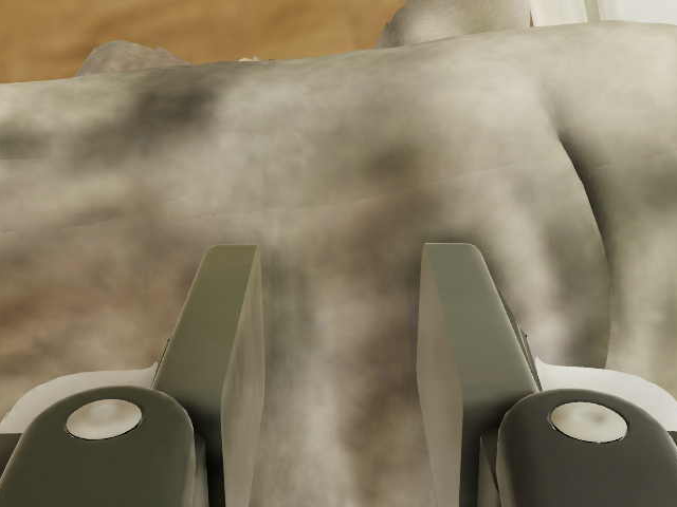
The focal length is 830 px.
Estimate how far from the lens point x=268, y=479 is. 12.2 cm.
How long would a straight line from point x=268, y=479 to point x=235, y=463 be? 4.9 cm.
So how far away from us is point x=331, y=469 in this picture? 12.7 cm.
